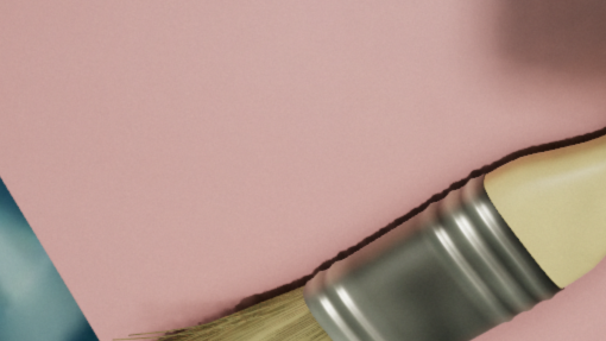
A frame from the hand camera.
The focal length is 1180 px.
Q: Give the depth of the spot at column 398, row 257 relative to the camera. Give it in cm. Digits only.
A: 21.4
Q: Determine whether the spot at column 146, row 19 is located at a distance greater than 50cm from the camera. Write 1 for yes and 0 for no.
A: 0
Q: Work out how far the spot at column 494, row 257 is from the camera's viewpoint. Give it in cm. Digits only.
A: 20.9
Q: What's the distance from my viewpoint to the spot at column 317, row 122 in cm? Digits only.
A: 21.9
